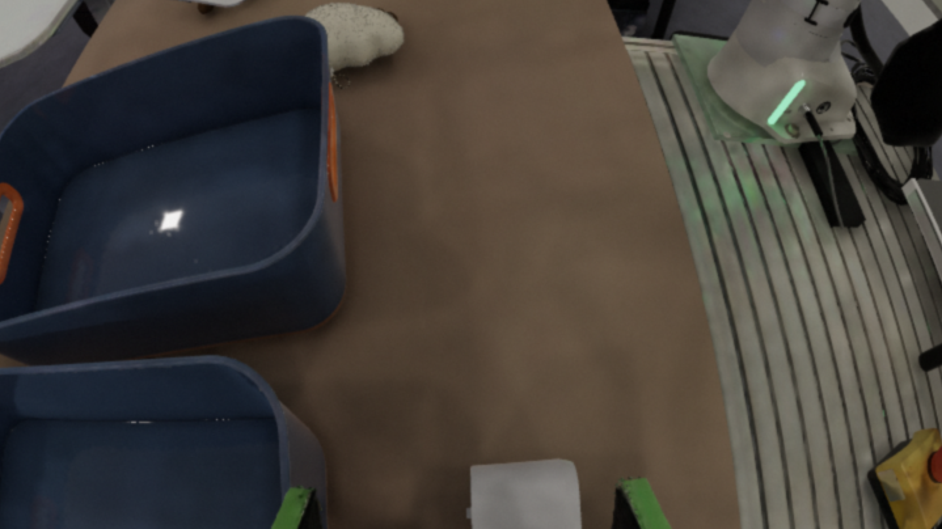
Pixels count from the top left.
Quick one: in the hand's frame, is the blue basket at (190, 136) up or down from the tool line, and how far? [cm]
12.2 cm up.
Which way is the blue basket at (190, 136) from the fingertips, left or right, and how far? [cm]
21.8 cm left.
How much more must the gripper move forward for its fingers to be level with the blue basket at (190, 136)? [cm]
About 26.9 cm.
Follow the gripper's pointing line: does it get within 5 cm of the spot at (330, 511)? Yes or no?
No.
